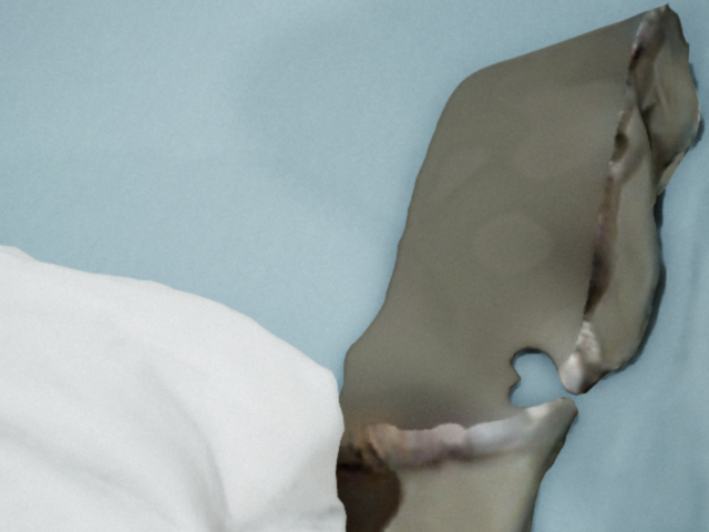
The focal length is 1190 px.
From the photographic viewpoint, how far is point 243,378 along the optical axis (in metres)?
0.39

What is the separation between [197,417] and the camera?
0.39 m

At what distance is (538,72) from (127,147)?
0.21m

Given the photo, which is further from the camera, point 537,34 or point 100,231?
point 537,34

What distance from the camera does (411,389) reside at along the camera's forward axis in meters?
0.49

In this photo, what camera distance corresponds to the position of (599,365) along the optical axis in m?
0.49

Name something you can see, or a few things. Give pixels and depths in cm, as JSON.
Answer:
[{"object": "brown cloth", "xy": [598, 118], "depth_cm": 52.6}]

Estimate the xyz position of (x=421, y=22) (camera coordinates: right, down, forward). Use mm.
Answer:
(35, -129, 627)

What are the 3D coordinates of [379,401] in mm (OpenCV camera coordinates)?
(10, 56, 489)

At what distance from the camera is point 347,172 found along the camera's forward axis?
0.57 m

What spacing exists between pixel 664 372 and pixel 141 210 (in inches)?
10.13

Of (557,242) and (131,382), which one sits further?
(557,242)

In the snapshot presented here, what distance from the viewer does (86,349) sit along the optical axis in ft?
1.25

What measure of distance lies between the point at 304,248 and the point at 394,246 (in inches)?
1.67

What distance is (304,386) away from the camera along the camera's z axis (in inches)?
15.67

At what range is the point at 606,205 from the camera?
20.29 inches

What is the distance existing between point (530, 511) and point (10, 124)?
1.101 ft

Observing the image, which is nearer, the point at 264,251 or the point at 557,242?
the point at 557,242
